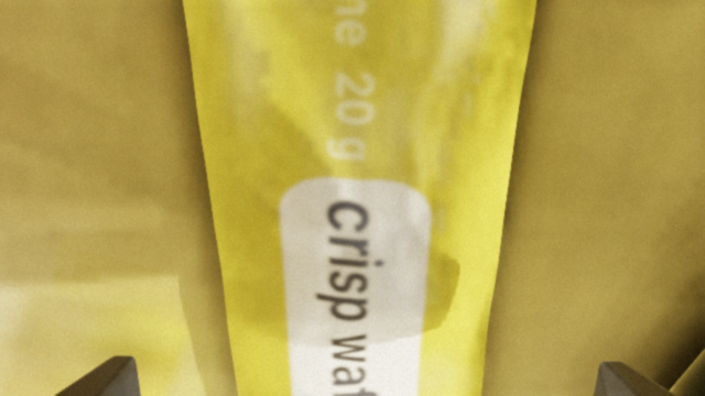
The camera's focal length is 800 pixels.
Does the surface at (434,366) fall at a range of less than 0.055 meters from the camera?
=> no
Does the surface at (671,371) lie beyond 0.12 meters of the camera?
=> yes
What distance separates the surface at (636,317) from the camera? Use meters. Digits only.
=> 0.147
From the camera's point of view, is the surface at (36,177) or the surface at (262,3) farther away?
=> surface at (36,177)
